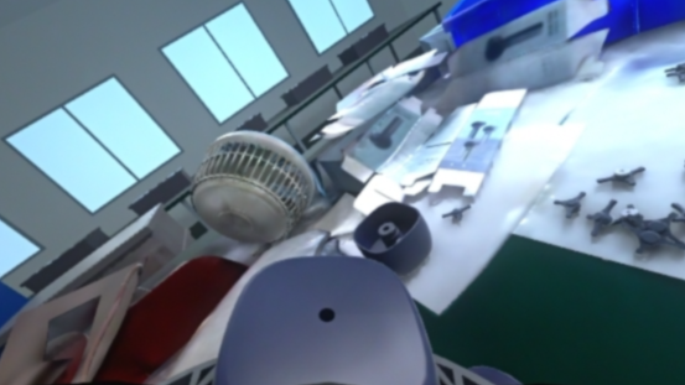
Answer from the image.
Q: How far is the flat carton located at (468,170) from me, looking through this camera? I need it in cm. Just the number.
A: 40.5
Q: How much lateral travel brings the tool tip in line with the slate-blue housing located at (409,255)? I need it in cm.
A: right: 9.9
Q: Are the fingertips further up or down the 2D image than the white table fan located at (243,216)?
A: down
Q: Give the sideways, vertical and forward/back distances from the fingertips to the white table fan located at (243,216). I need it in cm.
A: left: 14.9, up: 2.8 and forward: 36.5
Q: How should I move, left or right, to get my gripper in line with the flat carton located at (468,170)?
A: right
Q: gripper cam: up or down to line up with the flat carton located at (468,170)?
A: up
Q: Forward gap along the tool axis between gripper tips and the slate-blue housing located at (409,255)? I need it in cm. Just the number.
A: 19.3
